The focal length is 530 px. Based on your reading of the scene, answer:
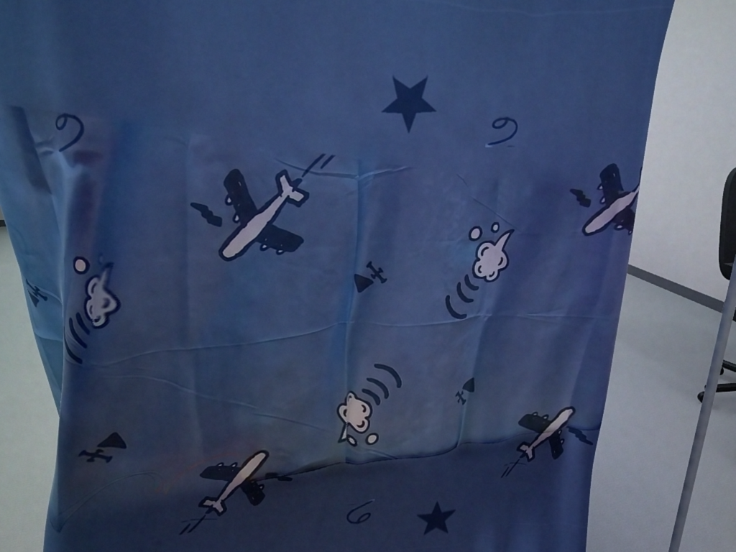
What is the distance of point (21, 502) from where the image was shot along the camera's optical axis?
74.72 inches

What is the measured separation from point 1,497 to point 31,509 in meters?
0.158

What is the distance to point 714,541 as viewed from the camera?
173.6cm

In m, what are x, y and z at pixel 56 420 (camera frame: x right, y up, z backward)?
(-1.415, -0.654, -2.394)

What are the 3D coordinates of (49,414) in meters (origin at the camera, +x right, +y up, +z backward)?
(-1.471, -0.640, -2.438)

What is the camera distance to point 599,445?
2.227m

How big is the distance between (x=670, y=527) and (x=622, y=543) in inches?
8.24

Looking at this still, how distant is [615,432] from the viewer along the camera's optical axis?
7.595ft

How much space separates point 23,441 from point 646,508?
8.156ft

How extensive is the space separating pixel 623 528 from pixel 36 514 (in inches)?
79.75

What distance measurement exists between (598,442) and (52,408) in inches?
97.72

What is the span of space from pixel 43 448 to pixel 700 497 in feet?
8.483

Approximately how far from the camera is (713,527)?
5.891 feet

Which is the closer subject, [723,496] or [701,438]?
[701,438]

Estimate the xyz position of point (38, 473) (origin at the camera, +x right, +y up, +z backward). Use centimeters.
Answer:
(-128.1, -76.7, -204.9)

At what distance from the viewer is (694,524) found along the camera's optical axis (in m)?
1.808

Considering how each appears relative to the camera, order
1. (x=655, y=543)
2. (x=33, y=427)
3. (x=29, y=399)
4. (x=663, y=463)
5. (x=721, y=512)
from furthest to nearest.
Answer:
(x=29, y=399) → (x=33, y=427) → (x=663, y=463) → (x=721, y=512) → (x=655, y=543)

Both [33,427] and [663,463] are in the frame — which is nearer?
[663,463]

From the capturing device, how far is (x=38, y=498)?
6.295 ft

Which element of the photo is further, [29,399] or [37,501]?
[29,399]

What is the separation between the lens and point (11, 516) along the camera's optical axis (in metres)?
1.835

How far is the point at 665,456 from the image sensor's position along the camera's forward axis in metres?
2.159

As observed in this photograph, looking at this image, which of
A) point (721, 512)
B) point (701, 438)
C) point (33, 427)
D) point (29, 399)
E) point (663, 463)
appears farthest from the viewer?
point (29, 399)
